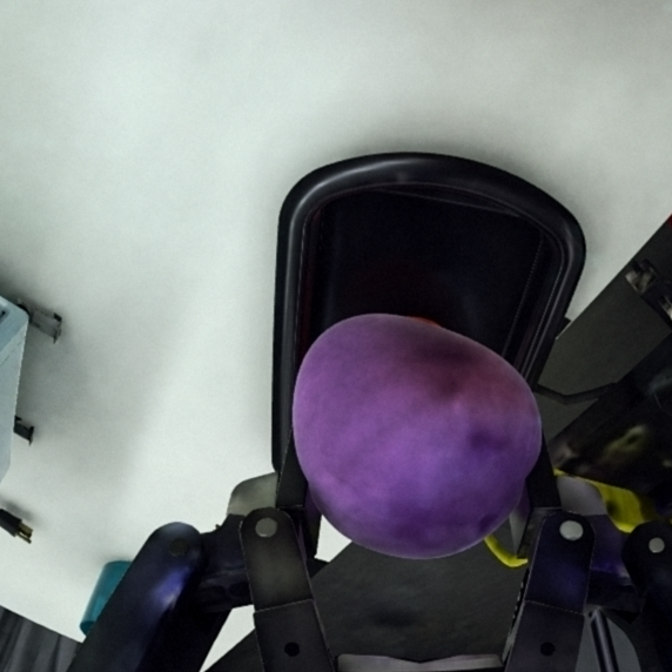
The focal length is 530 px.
- the purple plush fruit at (381, 449) est. width (inches): 2.2
- lens-to-purple plush fruit at (381, 449) distance (inches): 4.2
